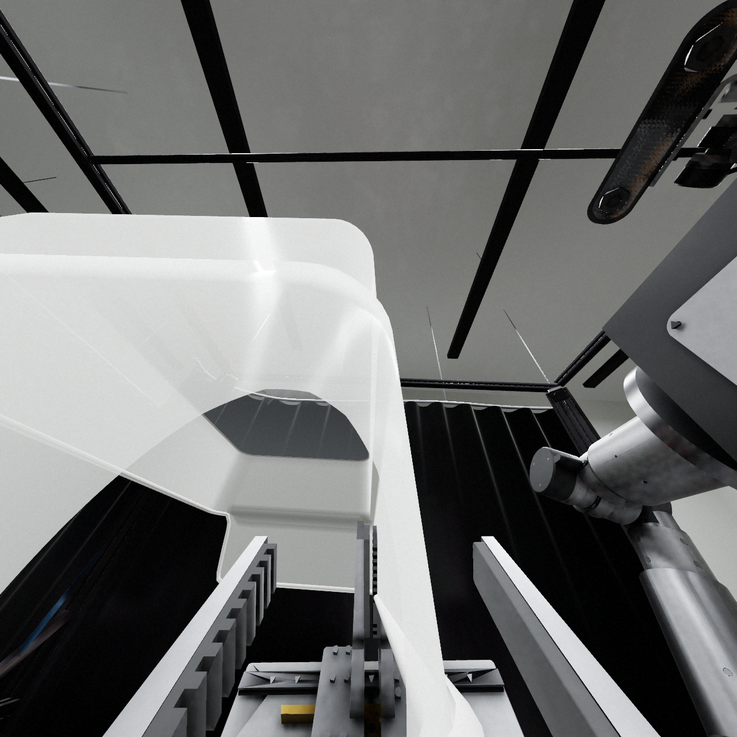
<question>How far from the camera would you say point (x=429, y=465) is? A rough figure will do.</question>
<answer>That's 1.46 m.</answer>
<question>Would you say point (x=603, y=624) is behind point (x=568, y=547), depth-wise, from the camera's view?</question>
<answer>no</answer>
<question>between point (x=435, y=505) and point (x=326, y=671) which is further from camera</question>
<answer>Point (x=435, y=505) sits farther back.</answer>
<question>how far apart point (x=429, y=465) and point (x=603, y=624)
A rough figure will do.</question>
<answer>Best guess: 0.91 m.</answer>
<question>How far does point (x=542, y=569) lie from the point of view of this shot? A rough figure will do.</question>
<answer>The depth is 1.09 m.</answer>
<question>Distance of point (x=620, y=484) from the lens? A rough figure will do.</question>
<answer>Depth: 0.27 m.</answer>
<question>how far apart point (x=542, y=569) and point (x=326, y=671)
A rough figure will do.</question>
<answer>About 1.49 m apart.</answer>
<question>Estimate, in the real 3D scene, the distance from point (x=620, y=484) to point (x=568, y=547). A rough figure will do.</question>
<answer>Around 1.38 m.</answer>
